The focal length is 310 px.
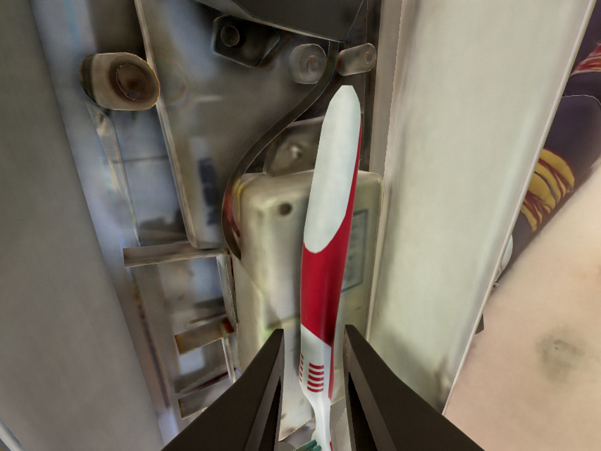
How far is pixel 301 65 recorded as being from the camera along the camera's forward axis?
0.10m

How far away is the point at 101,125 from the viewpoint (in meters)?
0.10

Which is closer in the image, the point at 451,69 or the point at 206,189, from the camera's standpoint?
the point at 451,69

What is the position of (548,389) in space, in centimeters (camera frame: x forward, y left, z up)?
(85.3, -69.8, -46.1)

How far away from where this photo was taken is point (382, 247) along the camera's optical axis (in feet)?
0.39

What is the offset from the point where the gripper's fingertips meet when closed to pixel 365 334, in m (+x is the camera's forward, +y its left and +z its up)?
(0.029, -0.024, -0.008)

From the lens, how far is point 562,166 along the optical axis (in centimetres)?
113.4

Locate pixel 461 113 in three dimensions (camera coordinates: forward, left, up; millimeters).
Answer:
(65, -34, 24)

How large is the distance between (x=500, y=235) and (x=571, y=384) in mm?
1139

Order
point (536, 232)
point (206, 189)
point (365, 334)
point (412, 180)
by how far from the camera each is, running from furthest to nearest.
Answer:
1. point (536, 232)
2. point (365, 334)
3. point (206, 189)
4. point (412, 180)

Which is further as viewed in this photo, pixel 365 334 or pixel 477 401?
pixel 477 401

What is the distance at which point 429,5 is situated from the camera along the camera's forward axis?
0.07 metres

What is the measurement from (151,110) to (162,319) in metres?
0.09

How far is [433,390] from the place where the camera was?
8.2 centimetres

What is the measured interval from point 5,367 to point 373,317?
0.387 feet

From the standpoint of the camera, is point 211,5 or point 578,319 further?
point 578,319

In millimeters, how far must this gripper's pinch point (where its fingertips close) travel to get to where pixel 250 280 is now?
31

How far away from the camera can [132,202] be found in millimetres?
109

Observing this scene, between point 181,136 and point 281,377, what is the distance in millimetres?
84

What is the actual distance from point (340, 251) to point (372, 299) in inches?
2.28

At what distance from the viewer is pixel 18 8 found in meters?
0.08

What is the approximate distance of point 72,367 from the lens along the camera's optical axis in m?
0.10

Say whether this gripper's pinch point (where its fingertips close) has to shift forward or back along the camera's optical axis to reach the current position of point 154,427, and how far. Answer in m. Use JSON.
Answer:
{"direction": "forward", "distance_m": 0.039}

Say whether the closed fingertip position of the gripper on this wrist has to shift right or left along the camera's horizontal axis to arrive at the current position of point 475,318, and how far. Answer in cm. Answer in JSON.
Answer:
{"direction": "right", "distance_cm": 3.2}

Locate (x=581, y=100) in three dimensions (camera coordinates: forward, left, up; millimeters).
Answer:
(1187, -1104, 491)

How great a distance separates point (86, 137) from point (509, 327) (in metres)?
1.25

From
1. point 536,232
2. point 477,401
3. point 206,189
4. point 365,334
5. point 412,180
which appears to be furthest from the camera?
point 536,232
